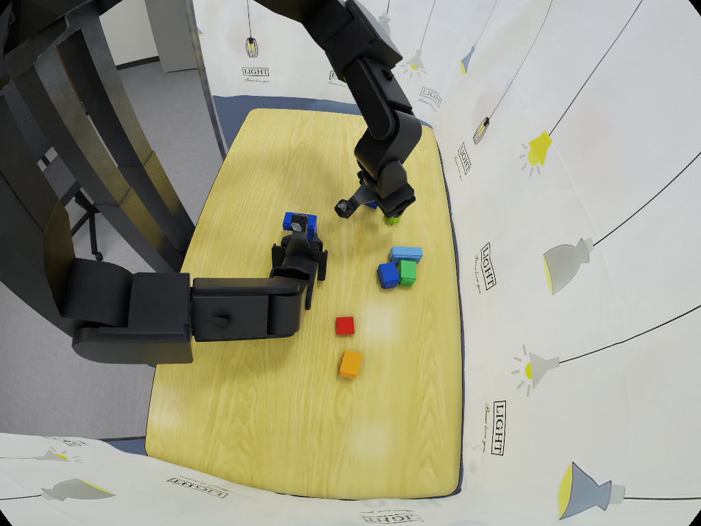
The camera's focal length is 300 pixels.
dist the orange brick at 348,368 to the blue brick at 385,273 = 19.6 centimeters
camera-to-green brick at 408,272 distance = 57.6 centimeters
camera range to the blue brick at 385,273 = 57.0 centimeters
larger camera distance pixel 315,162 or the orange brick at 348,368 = pixel 315,162
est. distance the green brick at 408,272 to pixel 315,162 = 37.9 centimeters
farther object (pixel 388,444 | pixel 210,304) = pixel 388,444
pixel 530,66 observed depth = 36.3 centimeters
